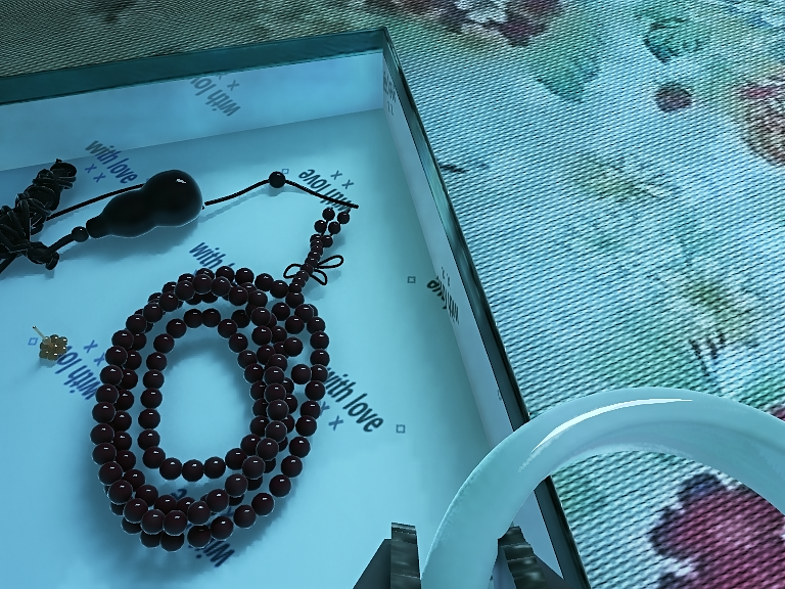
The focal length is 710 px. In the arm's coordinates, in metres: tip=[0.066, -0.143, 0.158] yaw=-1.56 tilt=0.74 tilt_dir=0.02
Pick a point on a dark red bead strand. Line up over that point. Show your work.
Dark red bead strand: at (278, 402)
Going straight down, the gripper lands: below the picture
Error right in the picture ≈ -0.038 m
Error up in the picture ≈ 0.052 m
Picture right, in the arm's axes = (cos(yaw), sin(yaw)) = (cos(-1.56), sin(-1.56)) = (0.011, -1.000)
Picture up, in the arm's axes = (-sin(yaw), cos(yaw)) = (1.000, 0.011)
Move = error right × picture right + error up × picture up = -0.038 × (0.011, -1.000) + 0.052 × (1.000, 0.011) = (0.052, 0.039) m
Goal = tip + move = (0.066, -0.143) + (0.052, 0.039) = (0.118, -0.104) m
Distance to move = √(0.052² + 0.039²) = 0.065 m
Lined up before moving (within 0.02 m)? 0.065 ≥ 0.02, so no
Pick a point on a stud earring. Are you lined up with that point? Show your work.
Stud earring: at (57, 347)
Going straight down, the gripper lands: below the picture
Error right in the picture ≈ -0.104 m
Error up in the picture ≈ 0.073 m
Picture right, in the arm's axes = (cos(yaw), sin(yaw)) = (cos(-1.56), sin(-1.56)) = (0.011, -1.000)
Picture up, in the arm's axes = (-sin(yaw), cos(yaw)) = (1.000, 0.011)
Move = error right × picture right + error up × picture up = -0.104 × (0.011, -1.000) + 0.073 × (1.000, 0.011) = (0.072, 0.105) m
Goal = tip + move = (0.066, -0.143) + (0.072, 0.105) = (0.138, -0.038) m
Distance to move = √(0.072² + 0.105²) = 0.127 m
Lined up (within 0.02 m)? 0.127 ≥ 0.02, so no
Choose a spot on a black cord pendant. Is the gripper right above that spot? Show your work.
Black cord pendant: at (175, 208)
Going straight down, the gripper lands: below the picture
Error right in the picture ≈ -0.076 m
Error up in the picture ≈ 0.116 m
Picture right, in the arm's axes = (cos(yaw), sin(yaw)) = (cos(-1.56), sin(-1.56)) = (0.011, -1.000)
Picture up, in the arm's axes = (-sin(yaw), cos(yaw)) = (1.000, 0.011)
Move = error right × picture right + error up × picture up = -0.076 × (0.011, -1.000) + 0.116 × (1.000, 0.011) = (0.115, 0.077) m
Goal = tip + move = (0.066, -0.143) + (0.115, 0.077) = (0.181, -0.066) m
Distance to move = √(0.115² + 0.077²) = 0.138 m
Lined up (within 0.02 m)? 0.138 ≥ 0.02, so no
